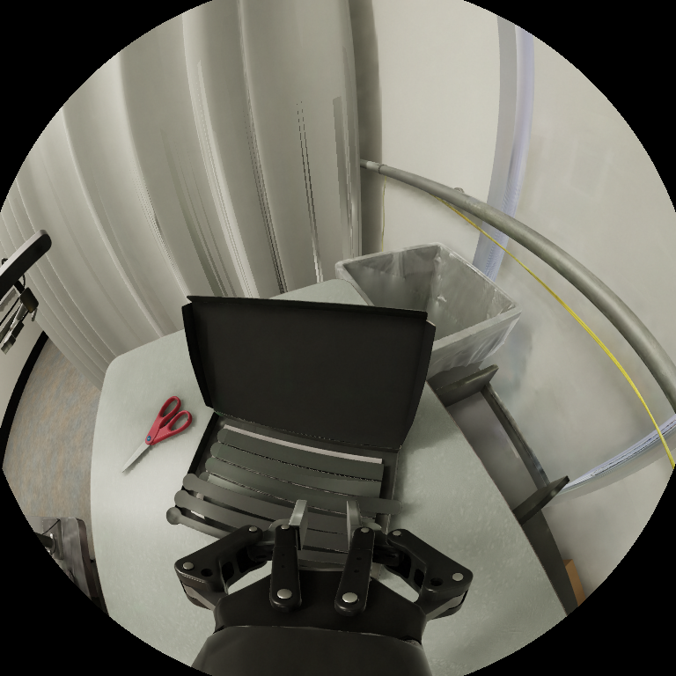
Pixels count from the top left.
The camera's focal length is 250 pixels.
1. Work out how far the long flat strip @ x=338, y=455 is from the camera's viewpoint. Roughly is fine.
28 cm
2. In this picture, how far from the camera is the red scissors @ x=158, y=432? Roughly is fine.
30 cm
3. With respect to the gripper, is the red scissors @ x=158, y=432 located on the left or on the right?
left
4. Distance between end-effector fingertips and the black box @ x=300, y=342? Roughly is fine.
16 cm
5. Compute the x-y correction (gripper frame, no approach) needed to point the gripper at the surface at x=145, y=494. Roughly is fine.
left: 27 cm, down: 9 cm
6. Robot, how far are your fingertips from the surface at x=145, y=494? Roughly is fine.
30 cm
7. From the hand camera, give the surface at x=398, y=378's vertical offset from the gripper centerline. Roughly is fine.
up: 10 cm
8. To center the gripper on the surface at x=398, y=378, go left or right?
right
